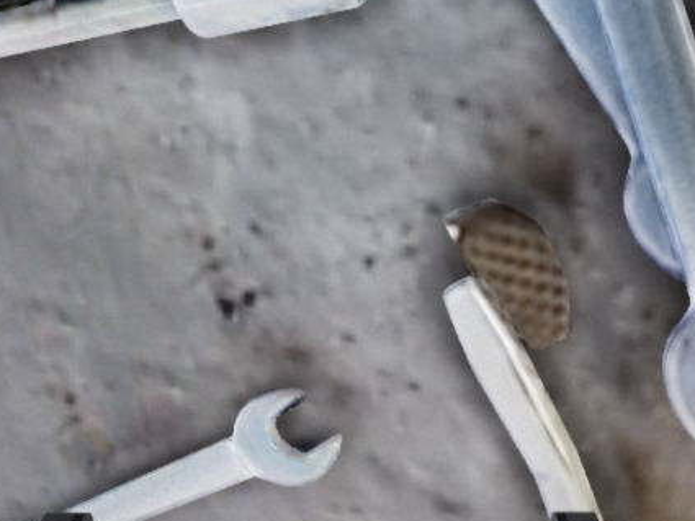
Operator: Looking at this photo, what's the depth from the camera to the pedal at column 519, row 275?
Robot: 22.9 cm.
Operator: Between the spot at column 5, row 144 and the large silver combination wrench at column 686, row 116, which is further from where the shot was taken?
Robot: The spot at column 5, row 144.
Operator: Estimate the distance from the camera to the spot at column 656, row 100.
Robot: 20.0 cm.
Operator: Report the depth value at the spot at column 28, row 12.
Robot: 22.6 cm.
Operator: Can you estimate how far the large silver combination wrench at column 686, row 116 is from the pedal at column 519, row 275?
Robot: 5.1 cm.
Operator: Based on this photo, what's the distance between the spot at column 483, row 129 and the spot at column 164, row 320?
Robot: 9.7 cm.
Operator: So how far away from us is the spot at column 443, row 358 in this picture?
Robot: 24.7 cm.
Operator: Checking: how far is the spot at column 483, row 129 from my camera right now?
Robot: 22.5 cm.
